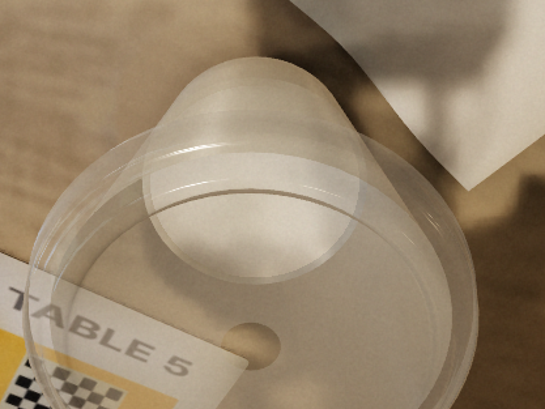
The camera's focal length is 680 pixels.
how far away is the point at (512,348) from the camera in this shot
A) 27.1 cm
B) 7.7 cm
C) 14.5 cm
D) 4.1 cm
A
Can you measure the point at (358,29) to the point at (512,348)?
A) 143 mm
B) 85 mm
A
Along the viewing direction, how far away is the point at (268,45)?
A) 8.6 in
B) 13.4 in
A
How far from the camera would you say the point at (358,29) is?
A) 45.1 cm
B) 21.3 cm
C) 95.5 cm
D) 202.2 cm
B
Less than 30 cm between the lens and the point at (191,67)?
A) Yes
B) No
A
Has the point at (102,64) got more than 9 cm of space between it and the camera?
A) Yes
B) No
A
